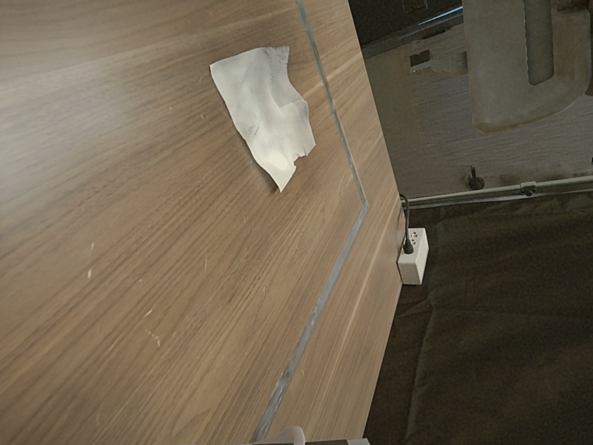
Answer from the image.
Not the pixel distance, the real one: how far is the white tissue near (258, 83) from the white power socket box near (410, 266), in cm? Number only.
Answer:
55.2
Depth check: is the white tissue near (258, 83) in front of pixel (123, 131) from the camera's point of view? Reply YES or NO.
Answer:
NO.
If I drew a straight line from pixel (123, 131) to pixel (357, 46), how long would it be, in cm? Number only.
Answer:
56.3
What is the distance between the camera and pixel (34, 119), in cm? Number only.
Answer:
19.4
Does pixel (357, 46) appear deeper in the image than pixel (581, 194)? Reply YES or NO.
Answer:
NO.
